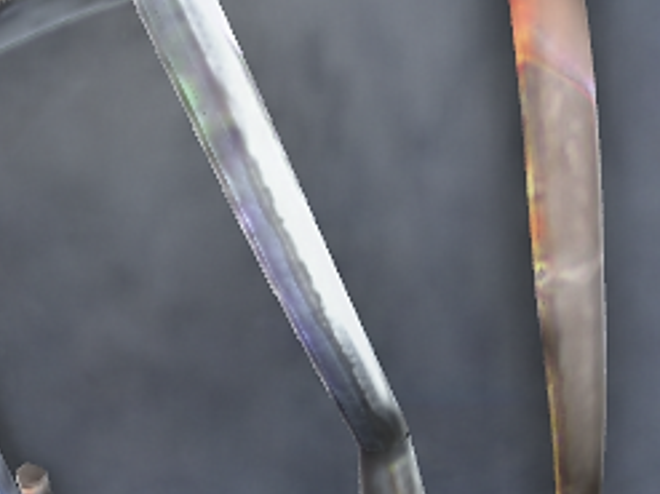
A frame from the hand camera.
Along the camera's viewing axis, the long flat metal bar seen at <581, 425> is 108 mm out.
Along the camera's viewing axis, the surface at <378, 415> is 77 mm out.
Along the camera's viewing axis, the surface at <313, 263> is 68 mm out.
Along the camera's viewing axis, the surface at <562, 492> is 115 mm out.
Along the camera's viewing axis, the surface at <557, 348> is 105 mm out.
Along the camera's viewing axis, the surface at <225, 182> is 65 mm out.
